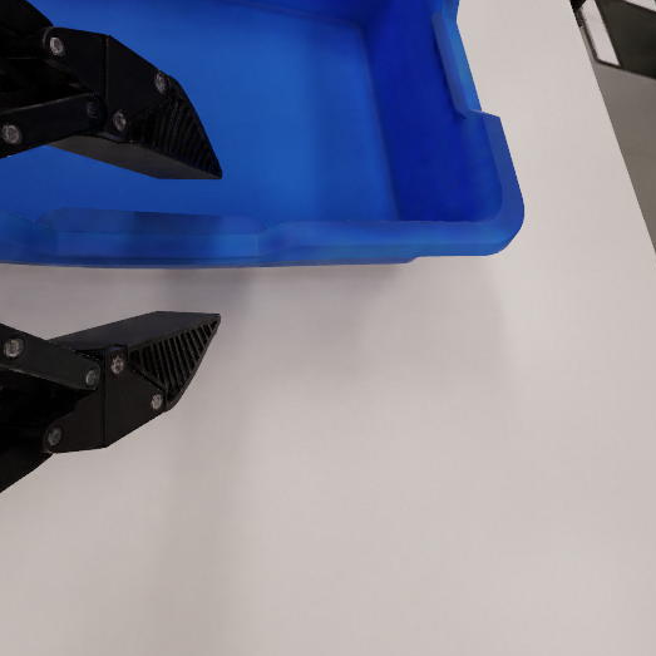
What is the Euclidean distance between pixel column 247, row 376 and pixel column 622, row 277? Report lengths in metres. Format: JSON
Answer:
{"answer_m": 0.272}
What is the Euclidean distance between pixel column 542, row 536 and pixel column 496, row 88? Report lengths in metres. Format: JSON
Answer:
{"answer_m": 0.309}
What is the Euclidean distance between pixel column 344, row 629 and pixel column 443, row 615? Report lengths in metres. Format: JSON
Answer:
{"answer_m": 0.047}
From the viewpoint of this shot, is pixel column 622, row 277 under 0.2 m away? Format: JSON
Answer:
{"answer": false}
Depth estimate for pixel column 344, row 629, please. Report lengths in metres. Format: JSON
Answer:
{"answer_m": 0.225}
Camera distance of pixel column 247, row 376? Report lengths in metres. Format: JSON
Answer:
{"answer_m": 0.243}
Check whether the distance from the camera to pixel column 443, row 615 is below 0.1 m. Format: JSON
Answer:
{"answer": false}
is pixel column 542, row 536 more distant from the lens than pixel column 496, row 88
Format: JSON
Answer:
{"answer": false}
